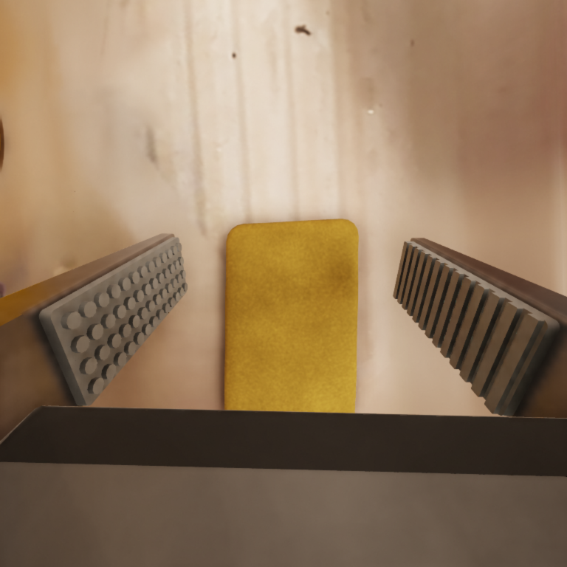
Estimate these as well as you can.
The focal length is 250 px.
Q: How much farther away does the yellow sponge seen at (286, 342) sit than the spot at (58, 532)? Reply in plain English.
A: My estimate is 114 millimetres.
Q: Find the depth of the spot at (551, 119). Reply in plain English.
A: 117 millimetres from the camera.
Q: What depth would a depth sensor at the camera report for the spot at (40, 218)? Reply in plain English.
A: Roughly 148 millimetres from the viewpoint.
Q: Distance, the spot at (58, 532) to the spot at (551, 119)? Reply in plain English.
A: It comes to 194 millimetres.
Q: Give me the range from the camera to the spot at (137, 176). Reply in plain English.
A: Depth: 145 millimetres.
